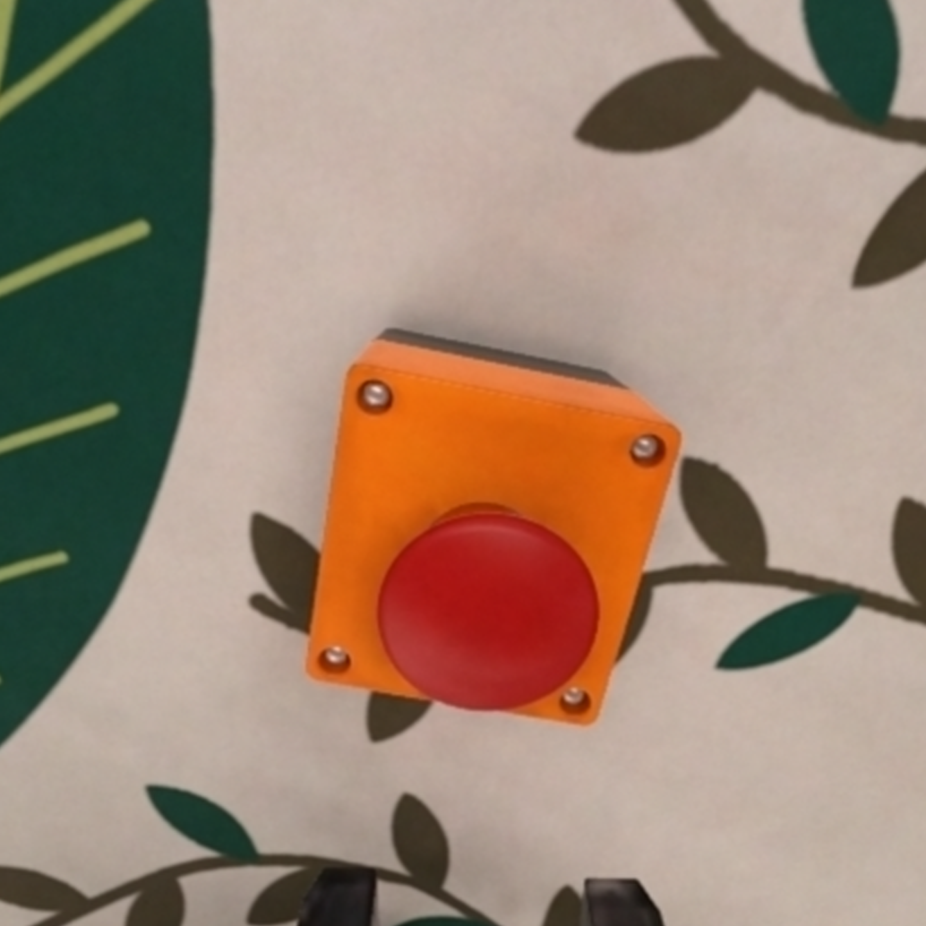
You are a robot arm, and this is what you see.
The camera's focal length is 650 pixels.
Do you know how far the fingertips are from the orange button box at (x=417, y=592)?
around 1.9 in
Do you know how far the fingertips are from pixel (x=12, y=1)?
around 9.0 in
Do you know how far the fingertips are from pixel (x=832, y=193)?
around 7.5 in
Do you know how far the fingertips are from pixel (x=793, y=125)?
around 7.6 in
